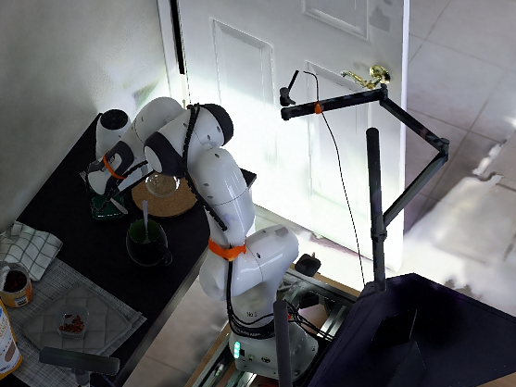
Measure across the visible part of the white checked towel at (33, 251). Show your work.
True size ≈ 15.0 cm
Opposite edges: (2, 233), (50, 262)
Size in the image = √((50 − 2)² + (262 − 233)²) = 56 px
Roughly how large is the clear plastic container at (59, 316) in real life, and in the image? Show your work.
True size ≈ 9.0 cm
Opposite edges: (55, 315), (87, 326)
Size in the image = √((87 − 55)² + (326 − 315)²) = 34 px
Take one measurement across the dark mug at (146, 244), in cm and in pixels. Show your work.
True size ≈ 12.7 cm
Opposite edges: (139, 218), (153, 265)
Size in the image = √((153 − 139)² + (265 − 218)²) = 49 px
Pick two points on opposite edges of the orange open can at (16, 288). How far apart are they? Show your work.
True size ≈ 10.1 cm
Opposite edges: (16, 267), (16, 307)
Size in the image = 307 − 267 = 40 px
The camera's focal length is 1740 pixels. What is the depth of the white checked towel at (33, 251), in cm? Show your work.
Depth = focal length × true size / size in the image = 1740 × 15.0 / 56 = 466.1 cm
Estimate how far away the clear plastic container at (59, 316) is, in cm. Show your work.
Depth = focal length × true size / size in the image = 1740 × 9.0 / 34 = 460.6 cm
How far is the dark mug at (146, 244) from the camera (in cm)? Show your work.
Depth = focal length × true size / size in the image = 1740 × 12.7 / 49 = 451.0 cm
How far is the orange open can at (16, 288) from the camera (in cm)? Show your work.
Depth = focal length × true size / size in the image = 1740 × 10.1 / 40 = 439.4 cm
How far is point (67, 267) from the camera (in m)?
4.558
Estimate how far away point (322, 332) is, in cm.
433.9
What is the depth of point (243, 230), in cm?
399.9
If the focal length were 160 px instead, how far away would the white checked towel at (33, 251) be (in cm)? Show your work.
Depth = focal length × true size / size in the image = 160 × 15.0 / 56 = 42.9 cm
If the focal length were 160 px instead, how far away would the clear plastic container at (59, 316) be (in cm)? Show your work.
Depth = focal length × true size / size in the image = 160 × 9.0 / 34 = 42.4 cm
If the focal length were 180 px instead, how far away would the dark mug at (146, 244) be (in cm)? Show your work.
Depth = focal length × true size / size in the image = 180 × 12.7 / 49 = 46.7 cm
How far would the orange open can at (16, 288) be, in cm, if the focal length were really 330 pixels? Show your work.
Depth = focal length × true size / size in the image = 330 × 10.1 / 40 = 83.3 cm
